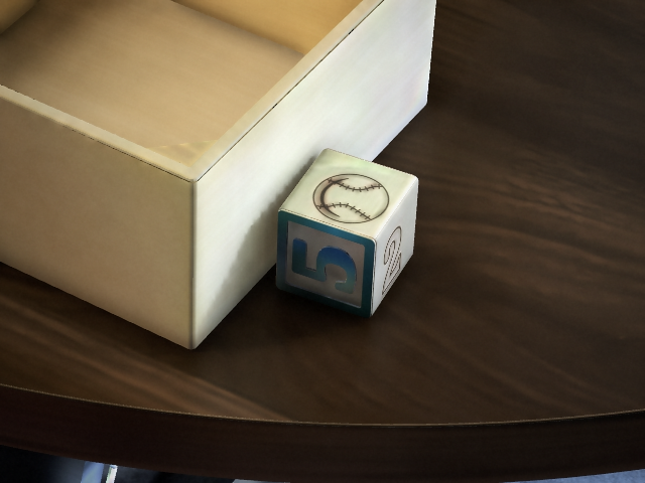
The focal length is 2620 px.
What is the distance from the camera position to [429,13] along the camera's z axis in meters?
0.777

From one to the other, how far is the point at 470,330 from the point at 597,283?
0.042 m

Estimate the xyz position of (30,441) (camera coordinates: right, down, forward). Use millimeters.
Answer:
(-80, 55, 721)

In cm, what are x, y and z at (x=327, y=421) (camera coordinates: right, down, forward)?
(0.1, 4.8, 70.3)

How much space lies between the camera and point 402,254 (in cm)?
74.1

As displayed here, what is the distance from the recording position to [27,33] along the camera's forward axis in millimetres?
819

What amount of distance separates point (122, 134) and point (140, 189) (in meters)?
0.093

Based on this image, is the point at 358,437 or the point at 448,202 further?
the point at 448,202

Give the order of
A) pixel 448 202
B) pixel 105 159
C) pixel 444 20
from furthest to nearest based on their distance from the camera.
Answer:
pixel 444 20, pixel 448 202, pixel 105 159

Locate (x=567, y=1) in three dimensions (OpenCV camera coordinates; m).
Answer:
(0.079, -0.078, 0.847)

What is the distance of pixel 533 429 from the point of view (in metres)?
0.707

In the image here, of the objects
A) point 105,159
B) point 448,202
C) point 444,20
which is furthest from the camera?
point 444,20

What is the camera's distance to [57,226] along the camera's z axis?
72.1 cm

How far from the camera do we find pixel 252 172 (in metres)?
0.709

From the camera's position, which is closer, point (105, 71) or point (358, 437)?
point (358, 437)

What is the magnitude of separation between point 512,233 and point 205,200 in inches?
4.44

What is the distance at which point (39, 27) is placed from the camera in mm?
822

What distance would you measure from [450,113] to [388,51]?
49 millimetres

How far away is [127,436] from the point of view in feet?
2.336

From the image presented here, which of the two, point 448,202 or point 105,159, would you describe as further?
point 448,202

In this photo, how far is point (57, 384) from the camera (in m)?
0.710

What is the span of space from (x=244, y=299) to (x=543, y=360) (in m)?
0.086

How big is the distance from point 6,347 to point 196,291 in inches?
2.23
